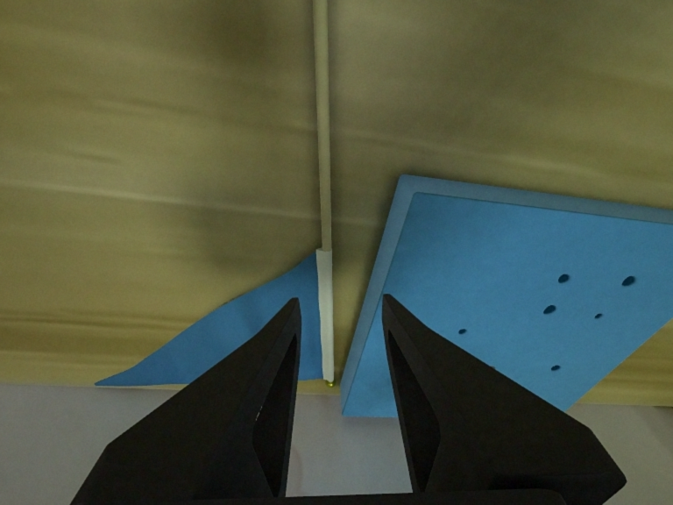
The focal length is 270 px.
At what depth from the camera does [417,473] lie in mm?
81

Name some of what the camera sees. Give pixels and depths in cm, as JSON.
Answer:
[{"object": "blue flag", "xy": [208, 347], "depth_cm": 21.2}]

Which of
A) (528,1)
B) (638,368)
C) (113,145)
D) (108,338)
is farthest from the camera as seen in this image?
(638,368)

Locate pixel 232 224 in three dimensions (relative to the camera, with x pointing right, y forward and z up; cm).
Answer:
(-6.0, 15.8, 1.6)

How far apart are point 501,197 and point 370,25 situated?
9.7 cm

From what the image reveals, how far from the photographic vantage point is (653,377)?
0.889 ft

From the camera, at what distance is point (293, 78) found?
0.395 ft

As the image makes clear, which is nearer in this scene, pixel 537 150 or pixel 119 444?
pixel 119 444

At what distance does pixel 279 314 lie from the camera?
9.6 centimetres

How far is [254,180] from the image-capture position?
0.473 ft

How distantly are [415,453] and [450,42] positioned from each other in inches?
6.12

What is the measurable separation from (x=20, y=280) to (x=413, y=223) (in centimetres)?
24.0

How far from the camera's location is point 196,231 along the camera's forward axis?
159mm

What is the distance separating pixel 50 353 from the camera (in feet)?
0.690

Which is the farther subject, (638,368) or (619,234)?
(638,368)

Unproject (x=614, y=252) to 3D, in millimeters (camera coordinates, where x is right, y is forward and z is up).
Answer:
(149, 147, 0)

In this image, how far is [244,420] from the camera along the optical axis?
2.15 inches

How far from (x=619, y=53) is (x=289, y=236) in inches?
6.96
